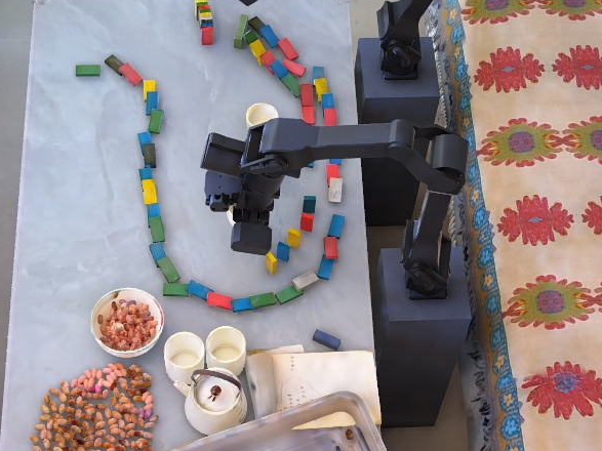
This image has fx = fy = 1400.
Find the depth of pixel x=545, y=273.
A: 5.35 m
B: 2.47 m

B

How far back from the lens is pixel x=400, y=432?
A: 4.65 m
B: 2.74 m
C: 1.61 m
D: 0.95 m

B

Depth reading at pixel x=112, y=121?
A: 8.59 m
B: 2.51 m
C: 1.36 m
D: 4.64 m

B

Is it more than 2 m from the camera to pixel x=321, y=98?
A: Yes
B: No

A

Can you measure pixel x=311, y=415 to pixel x=112, y=121?
A: 0.67 m
B: 0.39 m

A

